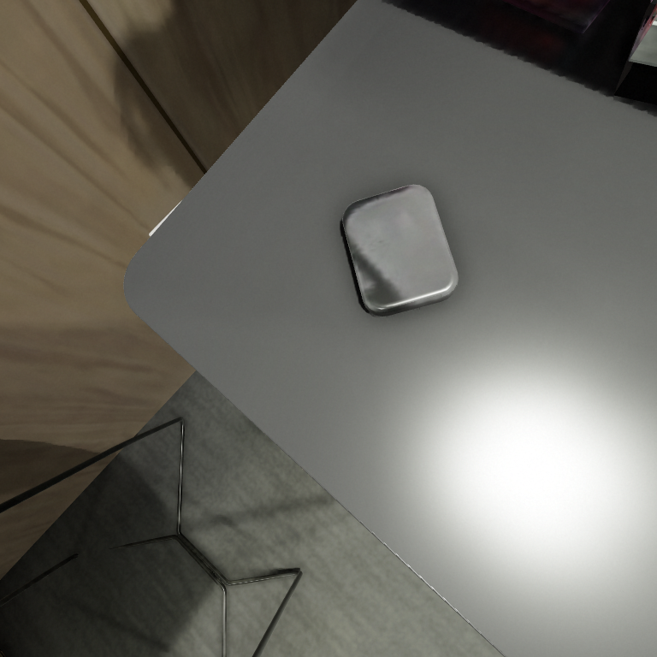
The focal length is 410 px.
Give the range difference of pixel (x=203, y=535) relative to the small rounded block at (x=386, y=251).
About 902mm

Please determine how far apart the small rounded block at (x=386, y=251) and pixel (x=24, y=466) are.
About 989mm

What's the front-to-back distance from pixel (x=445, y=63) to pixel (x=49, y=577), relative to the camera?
About 908mm

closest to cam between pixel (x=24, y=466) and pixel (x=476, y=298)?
Pixel (x=476, y=298)

